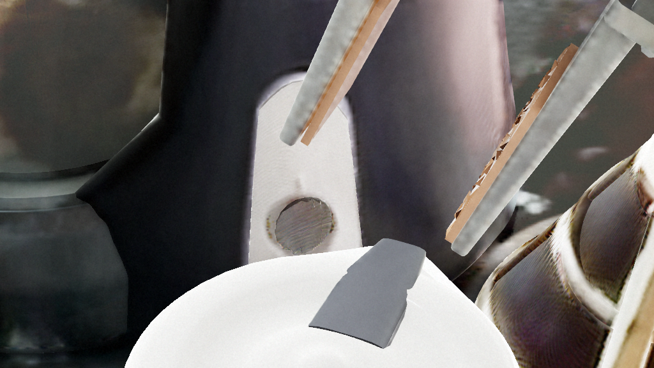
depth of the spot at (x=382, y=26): 49.3 cm
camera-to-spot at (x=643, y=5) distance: 42.8 cm
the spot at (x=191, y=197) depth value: 66.2 cm
